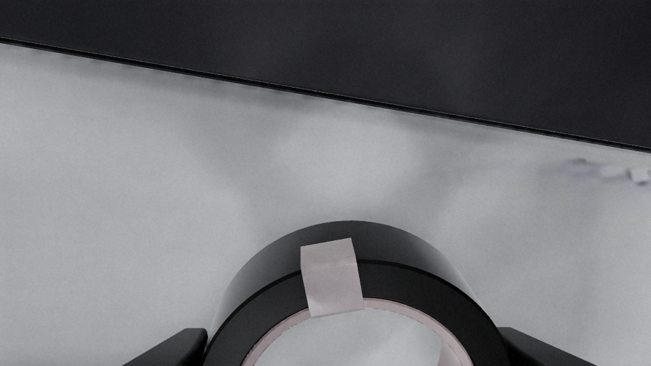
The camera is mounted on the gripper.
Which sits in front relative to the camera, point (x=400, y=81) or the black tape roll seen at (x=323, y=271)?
the black tape roll seen at (x=323, y=271)
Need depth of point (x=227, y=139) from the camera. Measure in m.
0.138 m
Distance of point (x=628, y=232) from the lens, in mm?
150 mm
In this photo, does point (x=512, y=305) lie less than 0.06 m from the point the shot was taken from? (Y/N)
N
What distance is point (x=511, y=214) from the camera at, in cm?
14.7 cm
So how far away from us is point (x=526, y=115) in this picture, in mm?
132 mm
